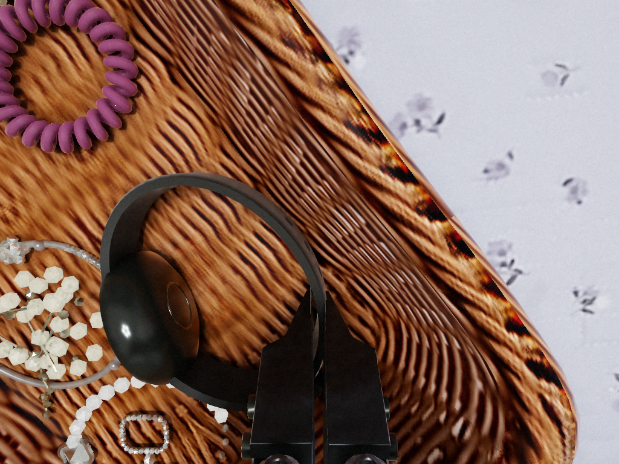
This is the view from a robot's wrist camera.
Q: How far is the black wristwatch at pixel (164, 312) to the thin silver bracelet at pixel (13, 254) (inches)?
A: 2.5 inches
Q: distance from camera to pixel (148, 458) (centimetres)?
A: That's 16.0 centimetres.
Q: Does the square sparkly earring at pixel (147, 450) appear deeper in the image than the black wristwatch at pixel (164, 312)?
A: yes
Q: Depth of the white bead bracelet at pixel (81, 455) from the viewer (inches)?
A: The camera is 6.3 inches from the white bead bracelet at pixel (81, 455).
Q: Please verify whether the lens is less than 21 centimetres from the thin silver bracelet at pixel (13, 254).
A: yes
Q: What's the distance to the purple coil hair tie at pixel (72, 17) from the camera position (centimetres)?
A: Estimated at 13.0 centimetres.
